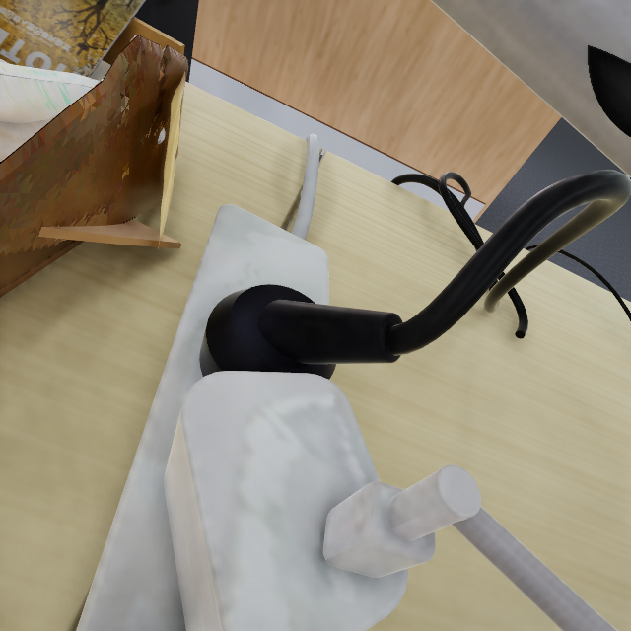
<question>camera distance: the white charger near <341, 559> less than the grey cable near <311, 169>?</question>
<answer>Yes</answer>
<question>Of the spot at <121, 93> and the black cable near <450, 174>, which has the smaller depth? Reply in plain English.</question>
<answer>The spot at <121, 93> is the nearer one.</answer>
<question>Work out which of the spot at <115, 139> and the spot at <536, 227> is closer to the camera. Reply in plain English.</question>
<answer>The spot at <536, 227> is closest.</answer>
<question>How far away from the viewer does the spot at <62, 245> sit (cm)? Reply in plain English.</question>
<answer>It's roughly 15.0 centimetres from the lens.</answer>
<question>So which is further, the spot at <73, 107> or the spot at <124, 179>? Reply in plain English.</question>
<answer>It's the spot at <124, 179>.</answer>
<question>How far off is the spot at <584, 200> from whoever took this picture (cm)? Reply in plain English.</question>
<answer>Maybe 8.2 centimetres.</answer>
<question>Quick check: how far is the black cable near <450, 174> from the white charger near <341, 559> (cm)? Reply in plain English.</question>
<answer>My estimate is 28.3 centimetres.</answer>
